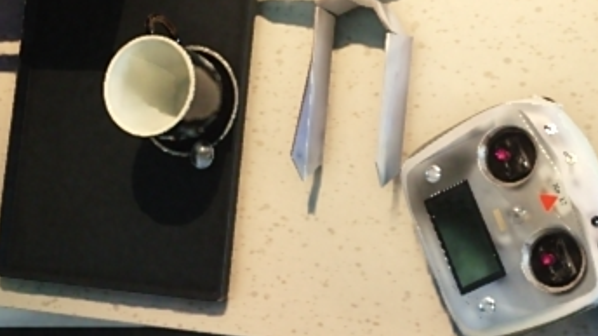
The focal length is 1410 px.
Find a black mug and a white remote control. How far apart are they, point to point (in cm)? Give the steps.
Black mug: at (146, 70), depth ≈ 127.5 cm
White remote control: at (510, 263), depth ≈ 109.9 cm
Gap in the image plane ≈ 32.5 cm
Depth gap = 127.5 - 109.9 = 17.6 cm
Distance = √(gap in the image plane² + depth gap²) = √(32.5² + 17.6²) = 37.0 cm
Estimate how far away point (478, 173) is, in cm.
112.2
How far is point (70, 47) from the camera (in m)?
1.375
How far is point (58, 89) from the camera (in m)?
1.373
